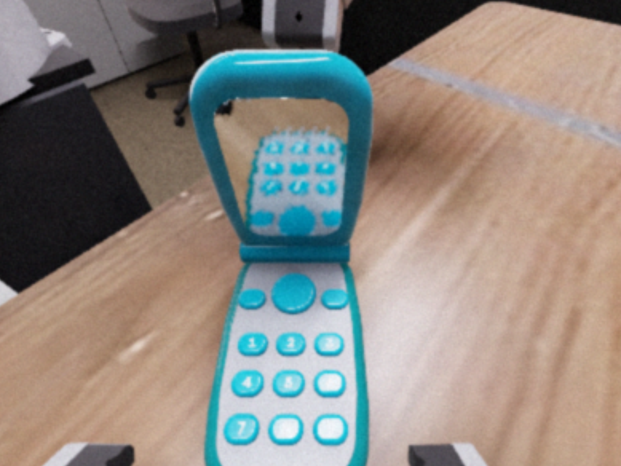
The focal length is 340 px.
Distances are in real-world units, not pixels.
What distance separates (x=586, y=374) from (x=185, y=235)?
174 millimetres

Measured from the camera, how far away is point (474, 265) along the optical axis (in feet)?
0.503

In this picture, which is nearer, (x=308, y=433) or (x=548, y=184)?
(x=308, y=433)

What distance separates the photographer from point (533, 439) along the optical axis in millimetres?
112

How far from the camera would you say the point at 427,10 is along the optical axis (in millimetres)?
1500

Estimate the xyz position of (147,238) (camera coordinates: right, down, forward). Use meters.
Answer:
(-0.079, 0.001, 0.168)

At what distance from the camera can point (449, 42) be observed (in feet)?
1.005

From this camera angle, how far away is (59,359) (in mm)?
132

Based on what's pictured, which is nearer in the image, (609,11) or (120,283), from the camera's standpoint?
(120,283)

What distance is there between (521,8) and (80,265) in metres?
0.472

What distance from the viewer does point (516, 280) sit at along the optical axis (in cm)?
14.8

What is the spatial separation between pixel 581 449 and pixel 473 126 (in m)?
0.180

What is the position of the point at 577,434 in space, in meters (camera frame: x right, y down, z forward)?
(0.086, 0.064, 0.112)

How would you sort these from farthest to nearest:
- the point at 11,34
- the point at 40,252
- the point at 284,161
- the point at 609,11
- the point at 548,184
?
the point at 609,11, the point at 40,252, the point at 11,34, the point at 548,184, the point at 284,161

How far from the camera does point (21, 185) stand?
0.278 meters

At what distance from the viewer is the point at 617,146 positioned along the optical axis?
20.5cm

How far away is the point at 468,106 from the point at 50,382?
0.902 ft
